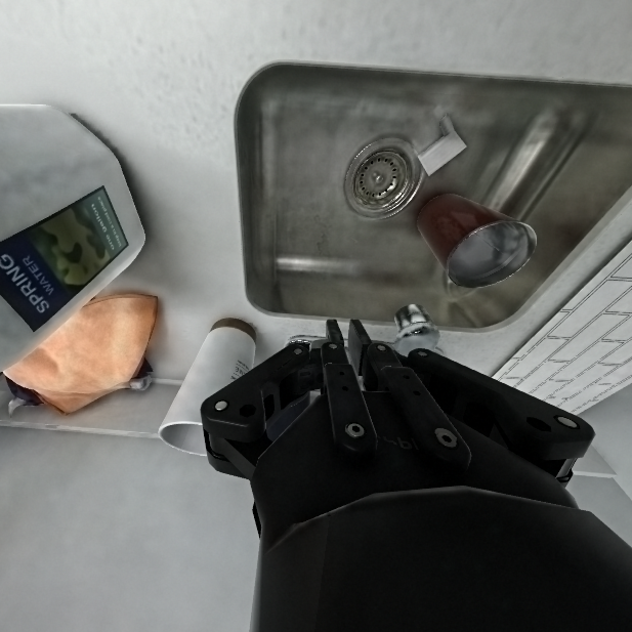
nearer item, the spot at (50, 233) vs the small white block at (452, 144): The spot at (50, 233).
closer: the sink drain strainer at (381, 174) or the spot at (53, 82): The spot at (53, 82).
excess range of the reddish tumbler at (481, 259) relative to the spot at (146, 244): 11.1 cm.
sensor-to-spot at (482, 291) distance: 44.4 cm.
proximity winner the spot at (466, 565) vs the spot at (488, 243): The spot at (466, 565).
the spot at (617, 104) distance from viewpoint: 27.7 cm.
